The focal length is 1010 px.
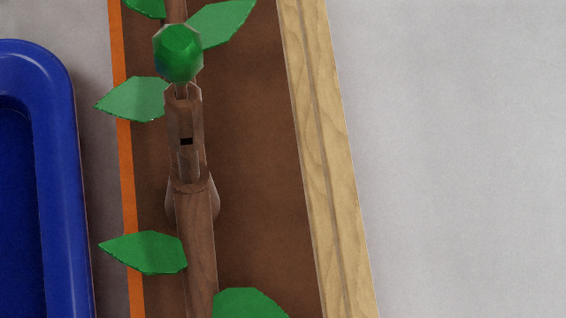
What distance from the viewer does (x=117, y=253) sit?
0.385 metres

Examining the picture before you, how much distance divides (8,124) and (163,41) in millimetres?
213

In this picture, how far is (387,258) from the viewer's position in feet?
1.563

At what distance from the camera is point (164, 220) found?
1.415ft

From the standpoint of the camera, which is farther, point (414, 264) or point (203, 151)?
point (414, 264)

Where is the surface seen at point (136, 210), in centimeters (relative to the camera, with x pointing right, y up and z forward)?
(-6.3, -2.2, 43.3)

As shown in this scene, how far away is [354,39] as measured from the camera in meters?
0.523

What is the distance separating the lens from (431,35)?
20.70 inches

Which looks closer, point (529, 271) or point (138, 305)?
point (138, 305)

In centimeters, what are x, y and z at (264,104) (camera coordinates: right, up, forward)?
(-0.8, 2.5, 45.6)

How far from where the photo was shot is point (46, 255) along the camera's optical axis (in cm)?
45.3

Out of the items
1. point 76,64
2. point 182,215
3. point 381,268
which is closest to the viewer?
point 182,215

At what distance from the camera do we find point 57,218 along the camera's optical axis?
17.65 inches

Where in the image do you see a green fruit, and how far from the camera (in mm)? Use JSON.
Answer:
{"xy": [180, 40], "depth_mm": 303}

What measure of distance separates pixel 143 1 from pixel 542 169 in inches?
8.38

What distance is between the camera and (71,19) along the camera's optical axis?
519 mm

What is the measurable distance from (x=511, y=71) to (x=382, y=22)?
0.234 feet
